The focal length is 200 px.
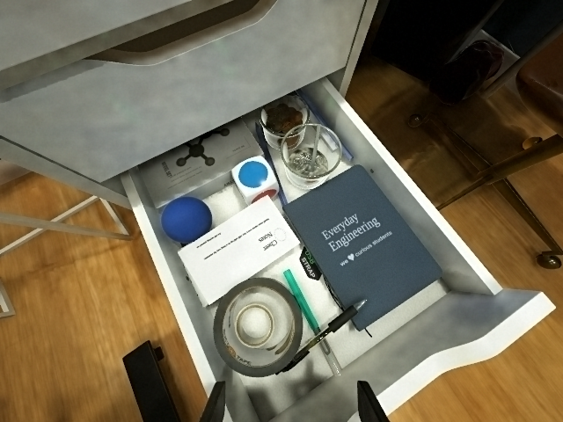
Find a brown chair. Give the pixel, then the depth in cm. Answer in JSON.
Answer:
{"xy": [546, 100], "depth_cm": 36.4}

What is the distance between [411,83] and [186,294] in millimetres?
1307

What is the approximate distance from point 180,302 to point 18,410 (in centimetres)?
101.0

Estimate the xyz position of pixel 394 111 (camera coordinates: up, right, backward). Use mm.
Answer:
(474, 536, -963)

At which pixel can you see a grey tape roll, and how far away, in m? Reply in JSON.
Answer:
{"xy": [284, 352], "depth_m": 0.216}

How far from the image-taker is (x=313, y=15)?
186mm

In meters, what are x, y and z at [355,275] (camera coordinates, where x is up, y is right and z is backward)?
(-0.081, 0.094, -0.256)

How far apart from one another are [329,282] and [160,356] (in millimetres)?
720

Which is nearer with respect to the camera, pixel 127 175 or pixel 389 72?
pixel 127 175

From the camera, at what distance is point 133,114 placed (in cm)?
17.8

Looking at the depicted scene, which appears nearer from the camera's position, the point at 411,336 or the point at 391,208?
the point at 411,336

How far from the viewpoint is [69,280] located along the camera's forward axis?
2.505 feet

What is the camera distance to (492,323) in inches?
7.39

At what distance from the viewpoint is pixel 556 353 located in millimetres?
678

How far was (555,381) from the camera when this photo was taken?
25.87 inches

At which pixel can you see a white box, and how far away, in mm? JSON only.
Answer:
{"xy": [252, 229], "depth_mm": 265}

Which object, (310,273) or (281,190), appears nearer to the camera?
(310,273)

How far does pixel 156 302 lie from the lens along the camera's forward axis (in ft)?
2.42

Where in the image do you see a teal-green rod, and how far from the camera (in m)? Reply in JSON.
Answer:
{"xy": [299, 299], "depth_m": 0.264}

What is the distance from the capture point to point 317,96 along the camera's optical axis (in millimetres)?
327

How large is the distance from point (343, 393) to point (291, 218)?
19.9 centimetres
